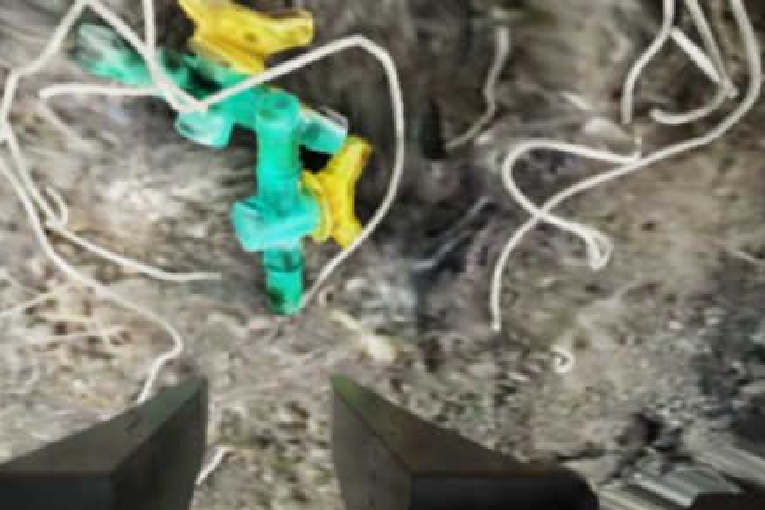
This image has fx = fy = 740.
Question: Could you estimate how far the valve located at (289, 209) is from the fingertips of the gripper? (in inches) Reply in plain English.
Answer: From the fingertips, the distance to the valve located at (289, 209) comes to 4 inches.

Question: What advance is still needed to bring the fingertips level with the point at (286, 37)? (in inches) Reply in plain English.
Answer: Along the gripper's pointing direction, the point at (286, 37) lies ahead of the fingertips by 5 inches.

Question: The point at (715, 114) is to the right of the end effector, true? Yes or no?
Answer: Yes.

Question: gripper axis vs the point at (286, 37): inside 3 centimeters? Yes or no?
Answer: No.

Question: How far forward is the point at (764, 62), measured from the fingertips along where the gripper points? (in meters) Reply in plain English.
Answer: The approach-axis offset between the TCP and the point at (764, 62) is 0.12 meters.

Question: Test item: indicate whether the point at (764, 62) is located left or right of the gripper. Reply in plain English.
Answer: The side of the gripper that the point at (764, 62) is on is the right.

